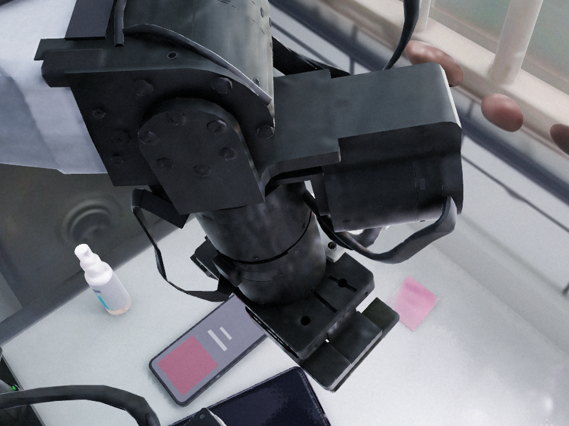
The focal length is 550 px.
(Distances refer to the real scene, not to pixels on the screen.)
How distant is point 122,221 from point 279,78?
79.5 centimetres

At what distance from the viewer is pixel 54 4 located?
192mm

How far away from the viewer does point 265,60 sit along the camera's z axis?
19.7 centimetres

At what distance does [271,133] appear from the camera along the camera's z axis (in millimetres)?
193

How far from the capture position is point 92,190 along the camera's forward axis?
1.034 meters

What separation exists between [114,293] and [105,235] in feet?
1.307

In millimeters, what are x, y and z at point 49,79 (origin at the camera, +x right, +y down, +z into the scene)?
(-73, -42, 173)

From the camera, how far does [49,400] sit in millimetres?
334

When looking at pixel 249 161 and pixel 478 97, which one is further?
pixel 478 97

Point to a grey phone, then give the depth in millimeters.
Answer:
(202, 351), 586 millimeters

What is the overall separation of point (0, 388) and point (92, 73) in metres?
0.468

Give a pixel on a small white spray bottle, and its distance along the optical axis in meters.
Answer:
[106,282], 0.575 meters

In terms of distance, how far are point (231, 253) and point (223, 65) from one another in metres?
0.120

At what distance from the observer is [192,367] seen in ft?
1.892

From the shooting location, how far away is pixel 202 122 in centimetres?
18.1

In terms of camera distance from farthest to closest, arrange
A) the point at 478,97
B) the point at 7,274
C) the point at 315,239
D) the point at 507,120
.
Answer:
the point at 7,274
the point at 478,97
the point at 507,120
the point at 315,239

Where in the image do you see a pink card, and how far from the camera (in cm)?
(410,290), 61.7 cm

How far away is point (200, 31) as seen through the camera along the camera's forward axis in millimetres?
181

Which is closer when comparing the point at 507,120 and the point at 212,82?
the point at 212,82

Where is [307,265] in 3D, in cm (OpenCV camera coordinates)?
(1.3, 2.9, 30.1)
